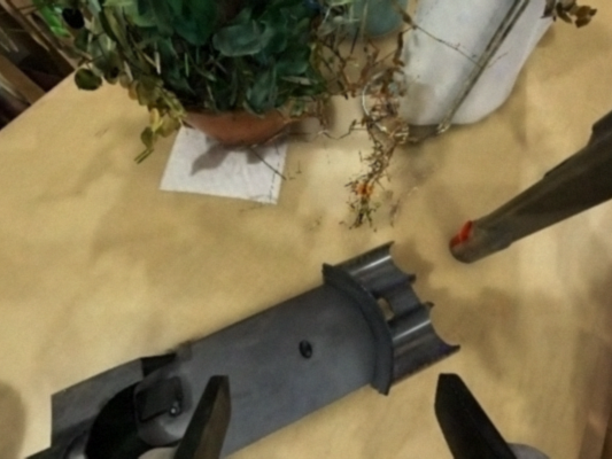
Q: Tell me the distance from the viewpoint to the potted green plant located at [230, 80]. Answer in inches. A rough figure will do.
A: Roughly 11 in from the viewpoint.
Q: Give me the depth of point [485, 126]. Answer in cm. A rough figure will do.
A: 35 cm or so.
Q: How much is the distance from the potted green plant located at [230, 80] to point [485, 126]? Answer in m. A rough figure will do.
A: I'd say 0.32 m.
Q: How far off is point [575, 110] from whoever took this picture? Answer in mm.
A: Estimated at 359 mm.
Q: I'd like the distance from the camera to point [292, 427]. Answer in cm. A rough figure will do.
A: Estimated at 24 cm.
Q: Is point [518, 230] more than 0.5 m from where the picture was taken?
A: no
